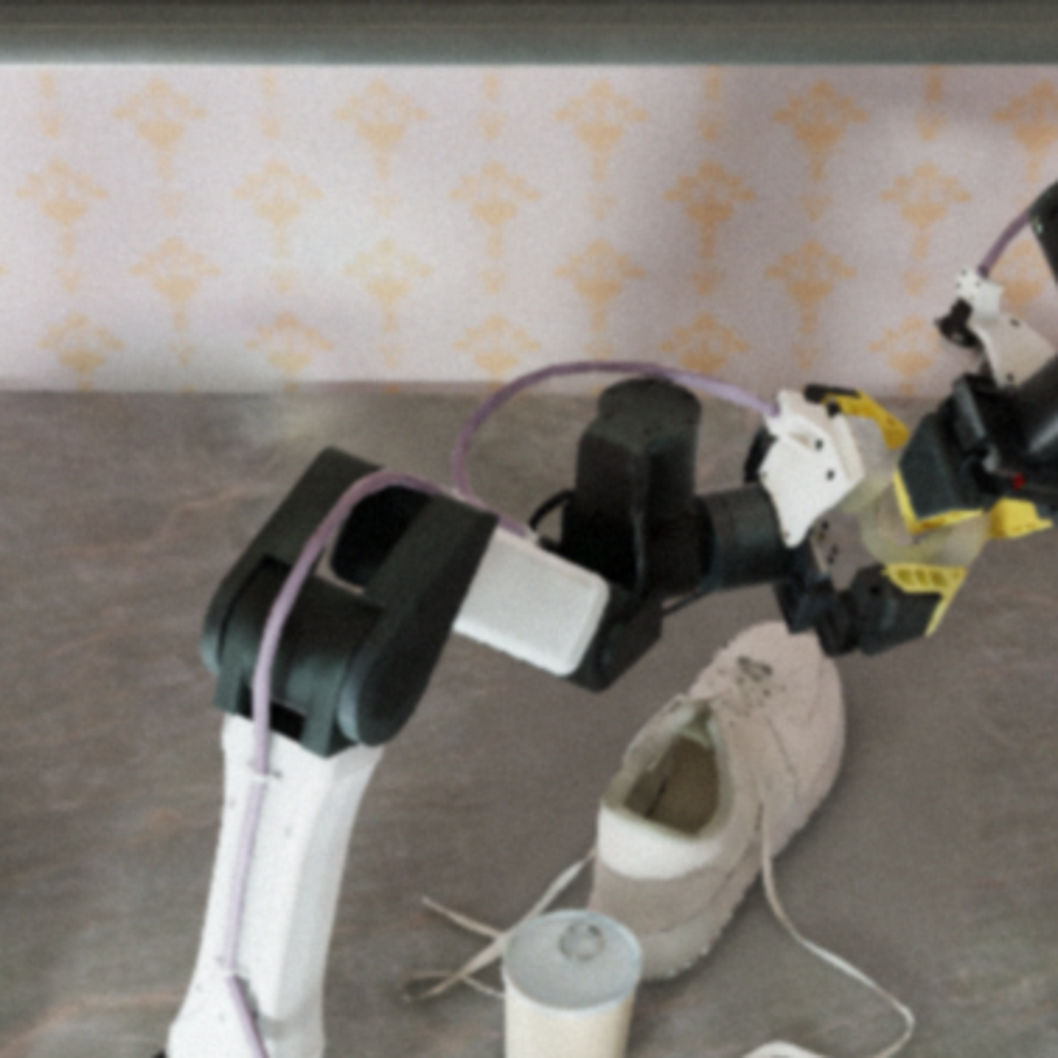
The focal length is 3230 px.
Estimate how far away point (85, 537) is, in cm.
214.0
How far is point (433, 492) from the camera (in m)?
1.534
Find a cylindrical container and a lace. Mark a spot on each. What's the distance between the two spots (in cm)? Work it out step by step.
Cylindrical container: pixel (587, 1008), depth ≈ 172.1 cm
Lace: pixel (475, 963), depth ≈ 185.0 cm
Offset across the image ≈ 6.6 cm
Depth offset = 185.0 - 172.1 = 12.9 cm
Straight-line distance = √(offset across the image² + depth offset²) = √(6.6² + 12.9²) = 14.5 cm
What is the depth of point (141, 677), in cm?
203.7
